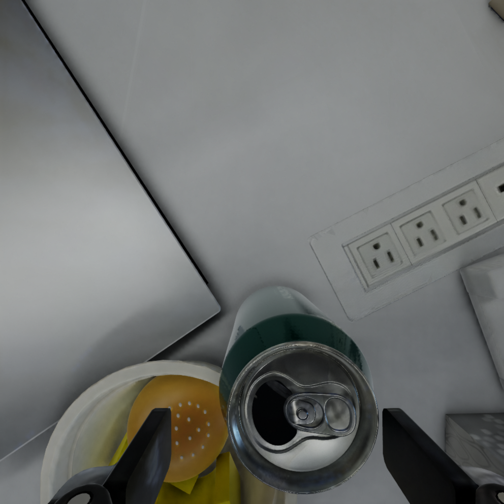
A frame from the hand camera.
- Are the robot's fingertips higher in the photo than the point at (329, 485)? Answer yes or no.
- Yes.
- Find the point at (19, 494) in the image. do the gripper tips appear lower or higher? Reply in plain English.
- In the image, the gripper tips appear higher than the point at (19, 494).
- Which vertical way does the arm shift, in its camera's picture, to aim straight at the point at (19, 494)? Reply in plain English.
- Looks like down.
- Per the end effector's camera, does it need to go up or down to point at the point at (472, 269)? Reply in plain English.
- Up.
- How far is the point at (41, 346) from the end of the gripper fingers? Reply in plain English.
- 16.3 cm from the fingertips.
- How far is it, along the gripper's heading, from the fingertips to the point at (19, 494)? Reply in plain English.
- About 11.1 cm.
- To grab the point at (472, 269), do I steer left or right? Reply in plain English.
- Right for the point at (472, 269).
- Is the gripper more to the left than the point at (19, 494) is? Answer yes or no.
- No
